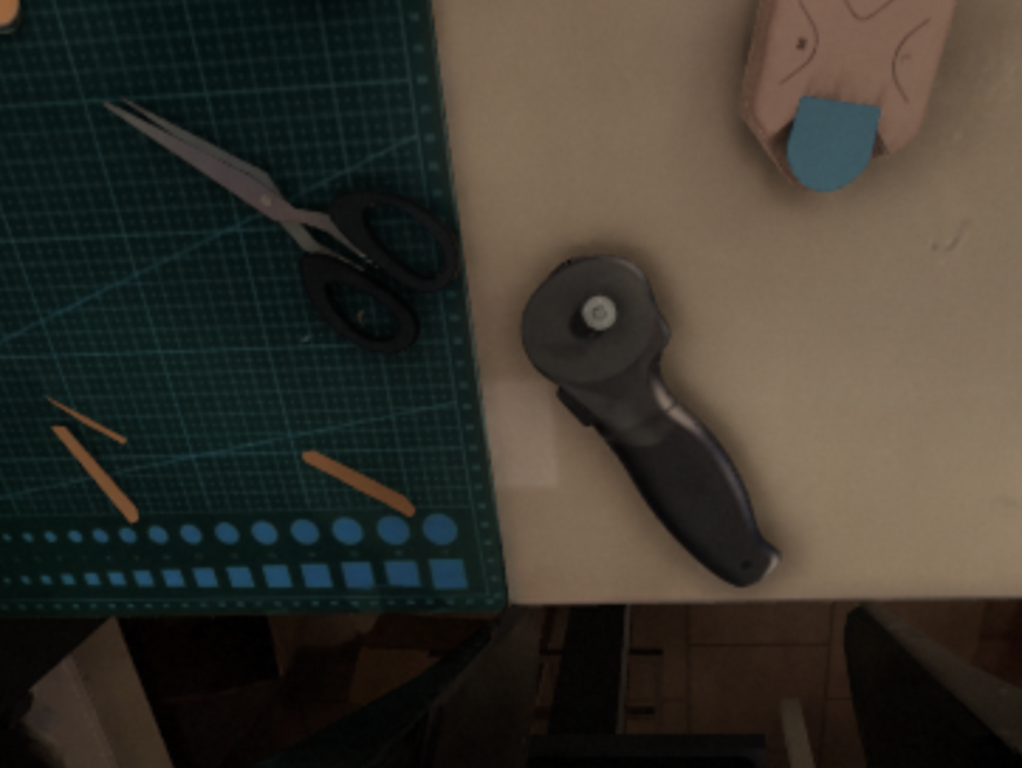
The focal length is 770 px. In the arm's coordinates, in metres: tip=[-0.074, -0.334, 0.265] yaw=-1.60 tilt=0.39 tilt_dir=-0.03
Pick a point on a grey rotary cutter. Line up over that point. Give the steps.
Grey rotary cutter: at (571, 331)
Going straight down, the gripper lands at: (672, 328)
Error right in the picture ≈ -0.040 m
Error up in the picture ≈ 0.005 m
Picture right, in the arm's axes = (cos(yaw), sin(yaw)) = (cos(-1.60), sin(-1.60)) = (-0.029, -1.000)
Picture up, in the arm's axes = (-sin(yaw), cos(yaw)) = (1.000, -0.029)
Move = error right * picture right + error up * picture up = -0.040 * (-0.029, -1.000) + 0.005 * (1.000, -0.029) = (0.006, 0.040) m
Target = tip + move = (-0.074, -0.334) + (0.006, 0.040) = (-0.068, -0.294) m
Distance to move = sqrt(0.006^2 + 0.040^2) = 0.040 m
Already lined up (within 0.02 m)? 0.040 >= 0.02, so no
